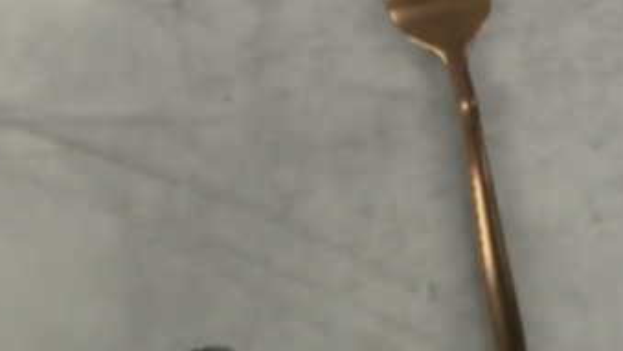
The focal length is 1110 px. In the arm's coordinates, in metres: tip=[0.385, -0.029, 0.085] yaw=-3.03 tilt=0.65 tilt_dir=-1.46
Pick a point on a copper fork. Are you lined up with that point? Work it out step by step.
Copper fork: pixel (445, 0)
Where the gripper would land if lowered vertically: (77, 154)
Error right in the picture ≈ 0.090 m
Error up in the picture ≈ 0.038 m
Picture right, in the arm's axes = (cos(yaw), sin(yaw)) = (cos(-3.03), sin(-3.03)) = (-0.994, -0.111)
Picture up, in the arm's axes = (-sin(yaw), cos(yaw)) = (0.111, -0.994)
Move = error right · picture right + error up · picture up = 0.090 · (-0.994, -0.111) + 0.038 · (0.111, -0.994) = (-0.085, -0.048) m
New position = tip + move = (0.385, -0.029) + (-0.085, -0.048) = (0.300, -0.077) m
Length of the move = √((-0.085)² + (-0.048)²) = 0.098 m
Lined up (within 0.02 m)? 0.098 ≥ 0.02, so no
